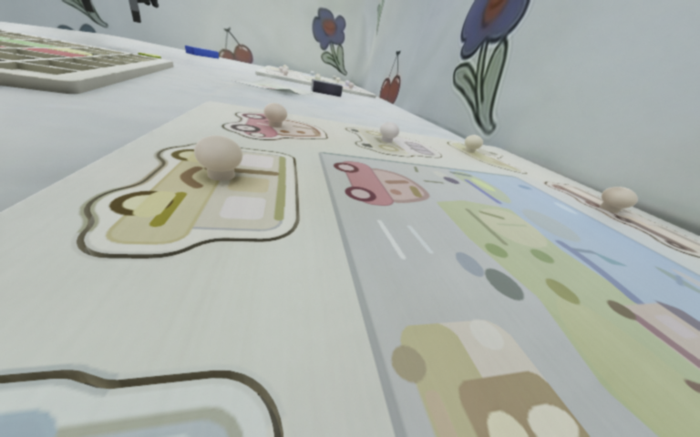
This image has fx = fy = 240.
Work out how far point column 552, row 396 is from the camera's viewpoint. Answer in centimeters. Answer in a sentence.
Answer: It's roughly 3.3 centimetres from the lens.
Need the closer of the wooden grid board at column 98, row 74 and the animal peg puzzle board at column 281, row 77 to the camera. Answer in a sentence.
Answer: The wooden grid board is in front.
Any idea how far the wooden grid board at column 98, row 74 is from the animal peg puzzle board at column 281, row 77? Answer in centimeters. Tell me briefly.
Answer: Roughly 31.9 centimetres in a straight line.
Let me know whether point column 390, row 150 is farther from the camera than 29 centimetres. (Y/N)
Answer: N
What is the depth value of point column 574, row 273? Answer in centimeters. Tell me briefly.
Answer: Roughly 6.0 centimetres.
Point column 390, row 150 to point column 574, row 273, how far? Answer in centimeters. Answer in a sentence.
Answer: My estimate is 9.1 centimetres.
